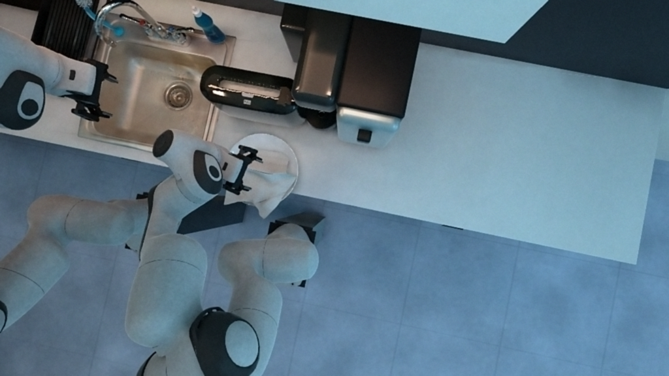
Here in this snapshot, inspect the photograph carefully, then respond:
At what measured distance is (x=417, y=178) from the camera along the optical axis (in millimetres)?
1132

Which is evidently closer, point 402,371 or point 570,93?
point 570,93

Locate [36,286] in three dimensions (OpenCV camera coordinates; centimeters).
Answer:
(-63.3, 21.1, 68.6)

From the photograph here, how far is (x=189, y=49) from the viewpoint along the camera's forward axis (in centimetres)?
117.2

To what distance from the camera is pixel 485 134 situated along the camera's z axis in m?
1.13

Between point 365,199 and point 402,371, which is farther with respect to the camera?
point 402,371

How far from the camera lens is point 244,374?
470 mm

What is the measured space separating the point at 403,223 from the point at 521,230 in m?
0.89

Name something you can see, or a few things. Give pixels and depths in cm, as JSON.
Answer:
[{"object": "white plate", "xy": [276, 147], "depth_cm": 113.6}, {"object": "glossy black oblong container", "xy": [240, 102], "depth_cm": 97.3}, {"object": "boxy black appliance", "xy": [366, 66], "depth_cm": 83.8}, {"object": "blue dish soap bottle", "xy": [206, 20], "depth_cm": 103.1}]

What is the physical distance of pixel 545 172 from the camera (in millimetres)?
1120

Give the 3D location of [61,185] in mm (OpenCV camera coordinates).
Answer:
(-1733, -15, 2048)

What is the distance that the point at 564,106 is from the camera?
1.13 m

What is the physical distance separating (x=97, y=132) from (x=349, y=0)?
1.13 metres

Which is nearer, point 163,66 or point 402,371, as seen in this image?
point 163,66

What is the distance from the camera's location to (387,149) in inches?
44.86

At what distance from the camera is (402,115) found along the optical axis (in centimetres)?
83.1

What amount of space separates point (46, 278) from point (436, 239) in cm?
178.1

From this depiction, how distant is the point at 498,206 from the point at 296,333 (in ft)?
4.69
